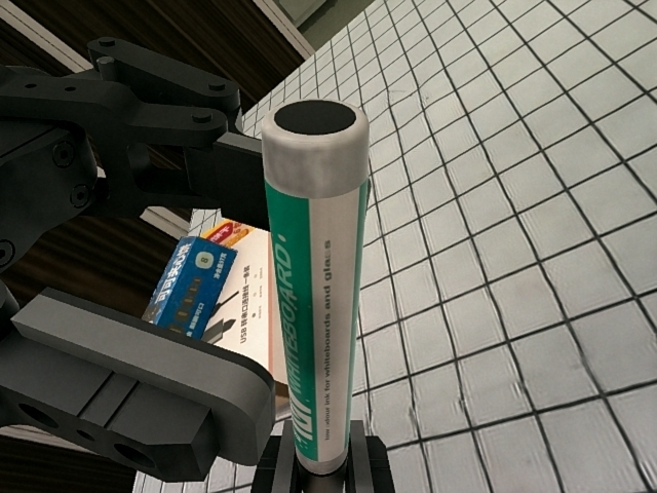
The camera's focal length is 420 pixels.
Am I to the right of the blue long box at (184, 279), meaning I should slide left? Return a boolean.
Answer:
true
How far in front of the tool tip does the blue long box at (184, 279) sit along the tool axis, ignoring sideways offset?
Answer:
309 mm
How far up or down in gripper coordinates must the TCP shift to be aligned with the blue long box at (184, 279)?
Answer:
down by 45 mm
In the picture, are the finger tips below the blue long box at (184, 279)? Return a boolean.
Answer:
true
